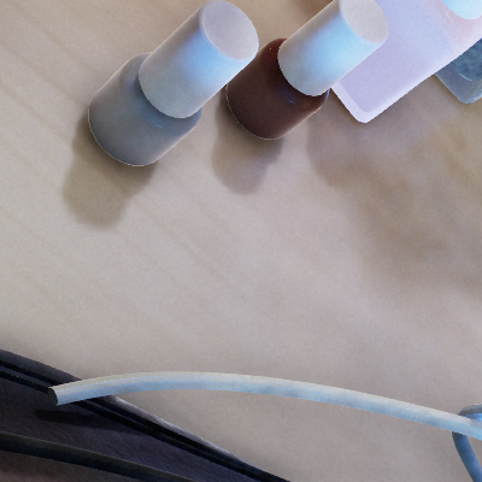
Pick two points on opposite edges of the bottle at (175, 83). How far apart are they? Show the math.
Physical size ≈ 1.7 cm
Endpoints: (145, 53), (202, 110)
Size in the image = √((202 − 145)² + (110 − 53)²) = 81 px
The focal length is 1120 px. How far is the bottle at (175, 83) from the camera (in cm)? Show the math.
Depth = focal length × physical size ÷ size in the image = 1120 × 1.7 ÷ 81 = 23.5 cm
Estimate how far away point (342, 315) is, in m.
0.269
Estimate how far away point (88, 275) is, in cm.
23.0
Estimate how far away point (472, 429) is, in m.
0.225
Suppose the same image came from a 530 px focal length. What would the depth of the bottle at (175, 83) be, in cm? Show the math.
Depth = focal length × physical size ÷ size in the image = 530 × 1.7 ÷ 81 = 11.1 cm
